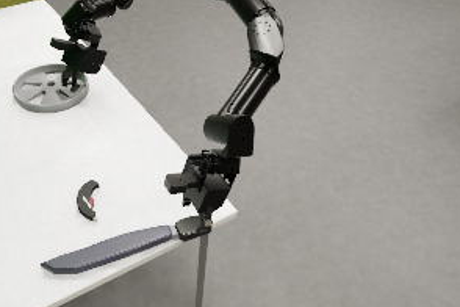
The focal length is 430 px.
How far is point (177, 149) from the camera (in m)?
1.485
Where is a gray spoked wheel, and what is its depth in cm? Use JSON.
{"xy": [43, 71], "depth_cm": 177.8}
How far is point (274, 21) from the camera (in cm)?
107.2
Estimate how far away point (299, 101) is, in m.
2.896
